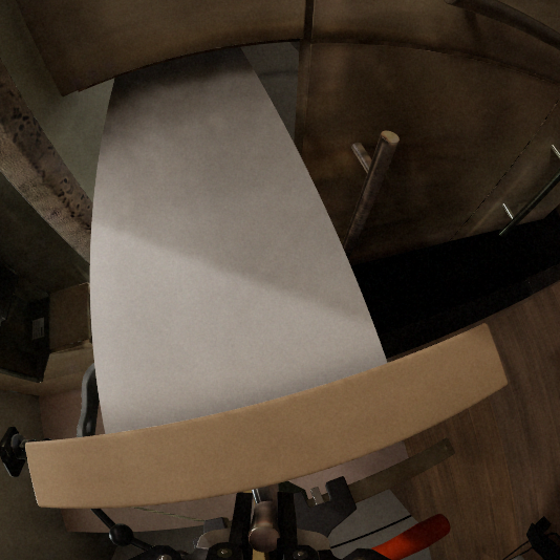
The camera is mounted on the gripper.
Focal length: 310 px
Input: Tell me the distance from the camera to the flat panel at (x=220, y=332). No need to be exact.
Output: around 9 centimetres
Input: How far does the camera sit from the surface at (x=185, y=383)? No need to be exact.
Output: around 8 centimetres
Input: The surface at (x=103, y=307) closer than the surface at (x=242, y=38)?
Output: yes
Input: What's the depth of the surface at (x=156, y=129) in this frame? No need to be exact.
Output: around 13 centimetres
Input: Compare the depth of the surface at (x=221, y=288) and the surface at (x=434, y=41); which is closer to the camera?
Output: the surface at (x=221, y=288)
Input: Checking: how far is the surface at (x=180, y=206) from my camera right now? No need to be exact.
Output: around 11 centimetres
